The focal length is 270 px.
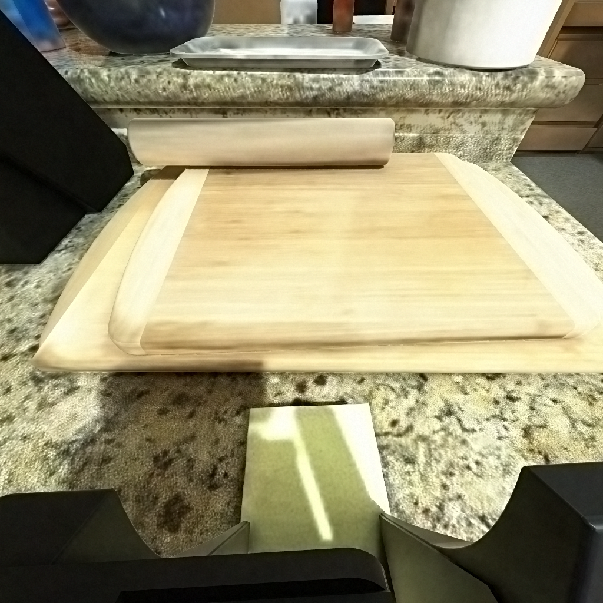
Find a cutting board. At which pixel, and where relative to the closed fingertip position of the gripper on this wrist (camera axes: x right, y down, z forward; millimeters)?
(325, 226), offset (17, -174, 120)

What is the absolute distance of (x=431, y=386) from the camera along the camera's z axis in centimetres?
18.7

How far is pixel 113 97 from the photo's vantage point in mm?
331

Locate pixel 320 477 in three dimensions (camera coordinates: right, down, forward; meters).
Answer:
(0.009, 0.085, 0.132)

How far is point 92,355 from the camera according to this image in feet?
0.605

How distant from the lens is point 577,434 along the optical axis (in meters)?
0.167

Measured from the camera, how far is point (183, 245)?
0.232 metres

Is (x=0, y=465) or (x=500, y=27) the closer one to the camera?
(x=0, y=465)

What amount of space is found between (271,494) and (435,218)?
25.5 centimetres

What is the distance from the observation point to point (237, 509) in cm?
14.4

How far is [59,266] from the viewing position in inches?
10.45

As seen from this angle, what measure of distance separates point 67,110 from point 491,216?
17.04 inches

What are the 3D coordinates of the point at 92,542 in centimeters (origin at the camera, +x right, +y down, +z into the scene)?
(-3.0, 3.4, 3.9)

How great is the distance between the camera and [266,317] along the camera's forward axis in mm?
183

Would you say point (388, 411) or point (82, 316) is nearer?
point (388, 411)

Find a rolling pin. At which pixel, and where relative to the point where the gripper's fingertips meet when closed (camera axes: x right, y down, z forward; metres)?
(367,136), offset (0.065, -0.283, 0.164)

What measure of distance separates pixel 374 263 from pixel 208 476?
18.0cm

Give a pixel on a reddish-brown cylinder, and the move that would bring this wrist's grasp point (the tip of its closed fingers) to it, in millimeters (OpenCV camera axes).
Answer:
[341,8], offset (68, -637, 367)

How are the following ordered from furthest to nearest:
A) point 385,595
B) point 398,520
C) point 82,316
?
point 82,316 > point 398,520 > point 385,595

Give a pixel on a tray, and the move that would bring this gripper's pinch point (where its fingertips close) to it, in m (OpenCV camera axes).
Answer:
(348, 58), offset (0.046, -0.369, 0.167)

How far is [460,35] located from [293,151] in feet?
0.729
